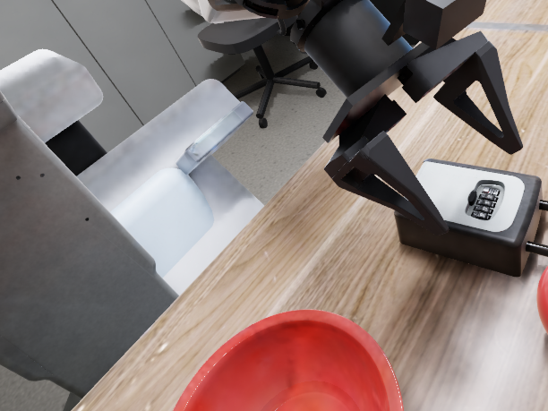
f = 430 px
Of the spot at pixel column 70, row 346 and the spot at pixel column 38, row 174, is the latter farther from the camera? Answer yes or no.
Answer:
no
Need depth of the spot at pixel column 130, row 223 from the camera. In m, please. Digits only.
Answer:
0.720
Depth estimate for the spot at pixel column 163, row 148, please. In m, please. Digits only.
Answer:
0.763
I'd like the distance from the camera to the spot at pixel column 541, row 64. In m, please. Digits only.
Answer:
0.501
Is the spot at pixel column 424, row 260 nearer to the point the photo was taken from than the spot at pixel column 295, row 155? Answer yes or no.
Answer:
yes
I want to know how far the spot at pixel column 70, row 346 is from the spot at pixel column 424, row 260. In m, please. Digits only.
Answer:
0.466
If you measured straight from the spot at pixel column 163, row 148 to the spot at pixel column 295, row 155 with a ruler, what would you get in m? Digits only.
Answer:
1.339
